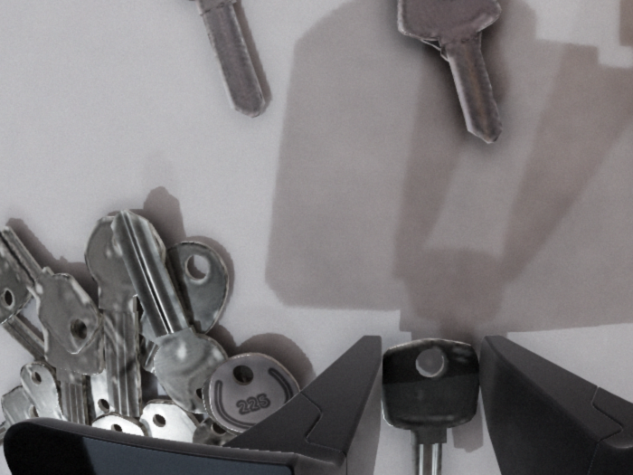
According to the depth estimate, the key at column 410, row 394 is 10 centimetres from the camera.
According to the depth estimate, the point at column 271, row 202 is 12 centimetres from the camera.
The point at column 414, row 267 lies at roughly 11 centimetres from the camera.
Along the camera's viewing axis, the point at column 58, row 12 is 12 centimetres out.
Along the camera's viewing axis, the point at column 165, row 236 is 12 centimetres out.
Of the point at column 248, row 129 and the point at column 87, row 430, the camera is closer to the point at column 87, row 430.
